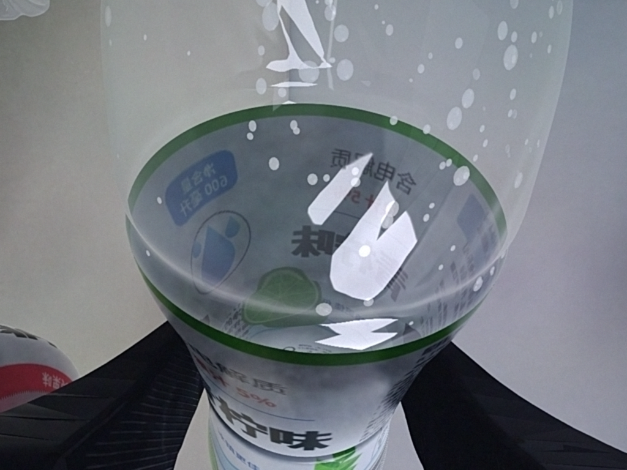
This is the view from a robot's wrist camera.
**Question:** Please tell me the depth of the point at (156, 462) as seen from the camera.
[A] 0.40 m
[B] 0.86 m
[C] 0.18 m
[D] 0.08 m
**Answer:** D

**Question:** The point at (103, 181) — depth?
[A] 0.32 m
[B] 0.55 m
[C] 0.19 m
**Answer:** A

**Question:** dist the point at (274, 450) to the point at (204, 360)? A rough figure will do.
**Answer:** 0.04 m.

